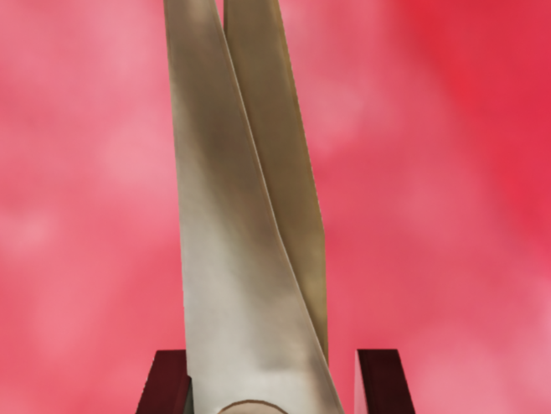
1. Is it the surface at (438, 178) or the surface at (230, 175) that's farther from the camera? Reply in plain English.
The more distant is the surface at (438, 178).
2. Which is the more distant of the scissors at (221, 127) and the surface at (354, 80)? Reply in plain English.
That's the surface at (354, 80).
3. What's the camera's distance to the surface at (397, 191)? Reply in plain English.
About 0.16 metres.
4. The surface at (438, 178) to the surface at (230, 175), how far? Reply in plain English.
About 0.06 metres, straight-line.
5. Check whether the distance from the camera to the surface at (445, 80) exceeds 0.2 metres.
No
6. Estimate how far the scissors at (221, 127) lies from the surface at (397, 191) in the physical scene. Reply in plain English.
I'd say 0.06 metres.
7. Need depth of the surface at (11, 117) from the camera. Reply in plain English.
Somewhere near 0.16 metres.
